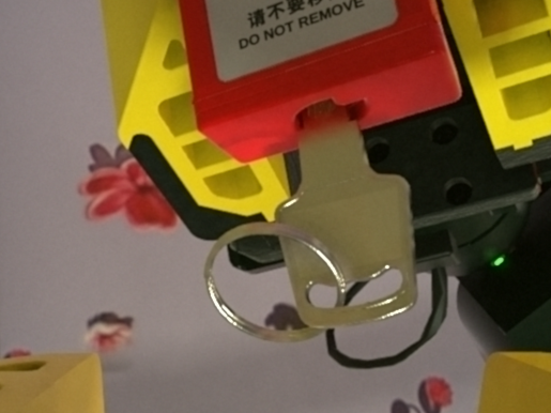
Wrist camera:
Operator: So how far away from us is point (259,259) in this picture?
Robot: 20.2 centimeters
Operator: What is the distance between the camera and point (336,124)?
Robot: 12.5 centimeters
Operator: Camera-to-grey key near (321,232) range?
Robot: 12.1 centimeters
